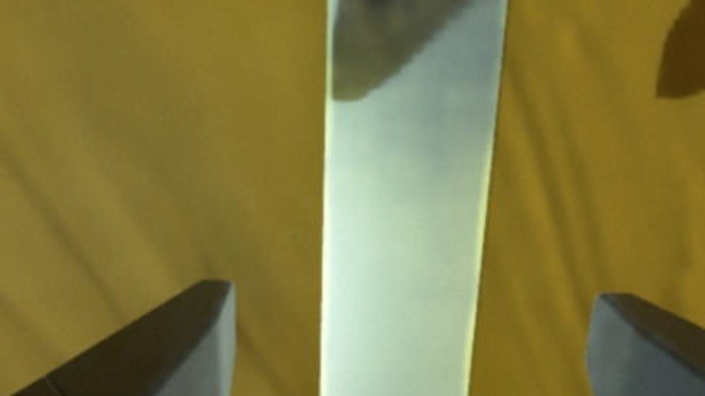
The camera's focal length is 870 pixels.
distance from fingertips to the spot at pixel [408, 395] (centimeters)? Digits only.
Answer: 5.0
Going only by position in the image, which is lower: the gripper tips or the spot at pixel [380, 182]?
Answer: the gripper tips
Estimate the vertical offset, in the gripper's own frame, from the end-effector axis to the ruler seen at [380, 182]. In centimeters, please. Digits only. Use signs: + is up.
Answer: 0.7
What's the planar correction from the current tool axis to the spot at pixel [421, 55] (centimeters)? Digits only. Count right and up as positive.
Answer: [0.3, 2.7]
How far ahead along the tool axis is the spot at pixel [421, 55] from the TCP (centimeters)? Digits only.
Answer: 3.4
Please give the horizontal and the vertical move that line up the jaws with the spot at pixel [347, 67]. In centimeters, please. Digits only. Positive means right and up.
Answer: [-0.8, 2.5]
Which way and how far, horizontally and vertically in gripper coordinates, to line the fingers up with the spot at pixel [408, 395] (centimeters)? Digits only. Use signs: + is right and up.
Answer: [0.4, -3.4]
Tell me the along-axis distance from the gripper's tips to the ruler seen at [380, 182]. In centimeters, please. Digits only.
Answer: 3.5
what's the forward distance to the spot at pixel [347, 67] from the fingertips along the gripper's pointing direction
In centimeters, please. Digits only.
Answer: 3.4
